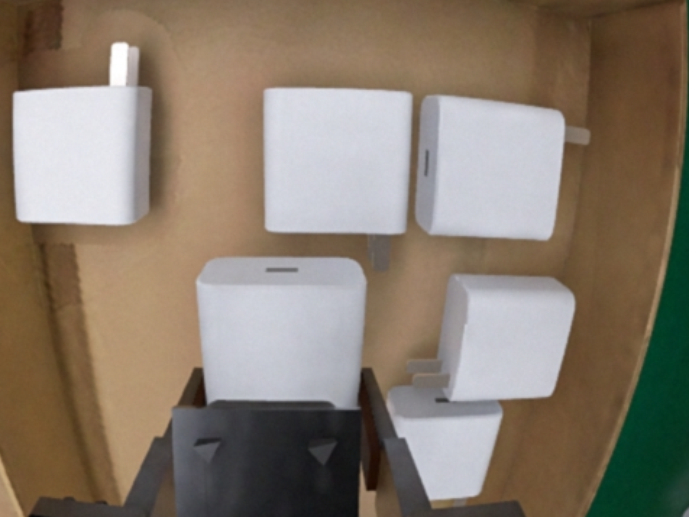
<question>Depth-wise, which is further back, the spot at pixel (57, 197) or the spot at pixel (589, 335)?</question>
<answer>the spot at pixel (589, 335)</answer>
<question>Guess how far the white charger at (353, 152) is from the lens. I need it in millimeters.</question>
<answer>161 millimetres</answer>
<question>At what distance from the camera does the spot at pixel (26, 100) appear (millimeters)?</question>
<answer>142 millimetres</answer>
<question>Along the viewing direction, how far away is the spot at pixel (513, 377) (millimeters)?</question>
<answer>194 millimetres</answer>
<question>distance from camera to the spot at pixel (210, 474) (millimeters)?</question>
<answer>63 millimetres</answer>
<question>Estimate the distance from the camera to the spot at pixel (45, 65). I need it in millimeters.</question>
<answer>164 millimetres</answer>
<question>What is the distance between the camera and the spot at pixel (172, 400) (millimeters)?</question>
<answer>213 millimetres</answer>
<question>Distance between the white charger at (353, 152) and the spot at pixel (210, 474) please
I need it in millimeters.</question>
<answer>121 millimetres</answer>
